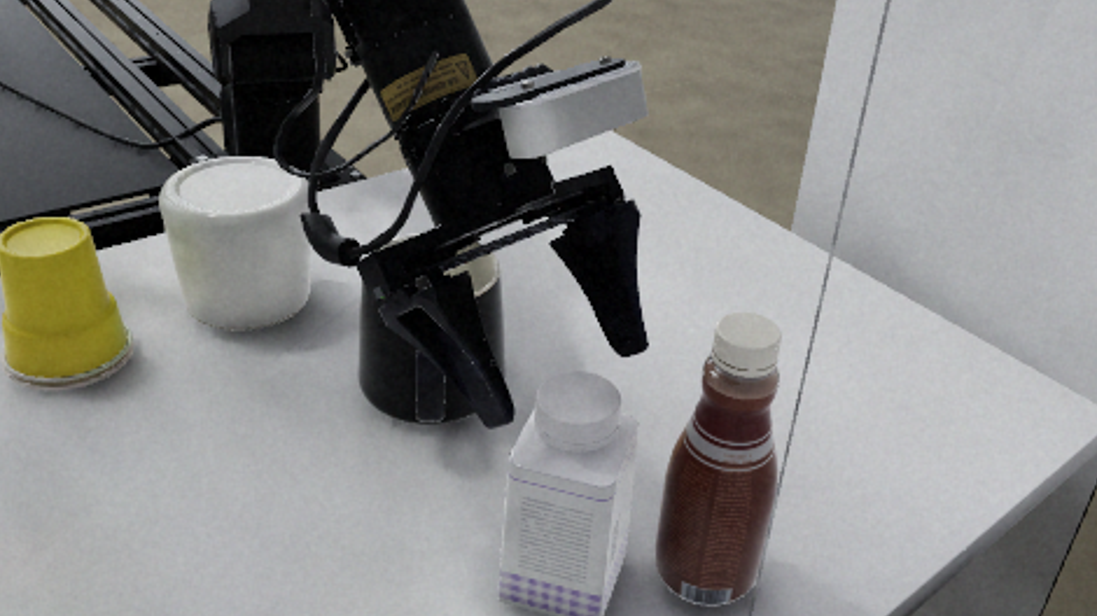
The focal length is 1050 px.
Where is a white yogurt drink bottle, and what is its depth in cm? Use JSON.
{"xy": [547, 484], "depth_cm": 49.5}
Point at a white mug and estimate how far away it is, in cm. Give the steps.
Pixel: (243, 283)
Edges: (234, 156), (234, 329)
Size in the image = 329 − 156 = 173 px
Actual size ≈ 12.0 cm
Depth = focal length × actual size ÷ size in the image = 1050 × 12.0 ÷ 173 = 72.8 cm
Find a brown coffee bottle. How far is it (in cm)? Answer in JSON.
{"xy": [692, 551], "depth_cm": 53.1}
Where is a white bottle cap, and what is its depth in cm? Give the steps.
Pixel: (568, 409)
Edges: (534, 411), (620, 411)
Size in the image = 620 − 534 = 86 px
Actual size ≈ 4.0 cm
Depth = focal length × actual size ÷ size in the image = 1050 × 4.0 ÷ 86 = 48.8 cm
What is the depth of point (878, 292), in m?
0.850
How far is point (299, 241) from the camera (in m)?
0.706
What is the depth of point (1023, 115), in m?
0.775
